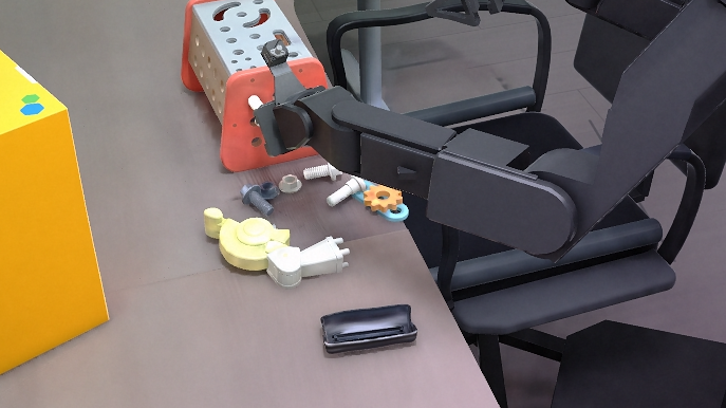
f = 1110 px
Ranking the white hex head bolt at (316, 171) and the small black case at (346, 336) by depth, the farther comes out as the white hex head bolt.
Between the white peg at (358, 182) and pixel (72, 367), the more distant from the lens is the white peg at (358, 182).
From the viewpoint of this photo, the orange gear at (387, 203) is 152 cm away.
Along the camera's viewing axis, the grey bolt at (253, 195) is 153 cm out.
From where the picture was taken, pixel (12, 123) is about 116 cm away.
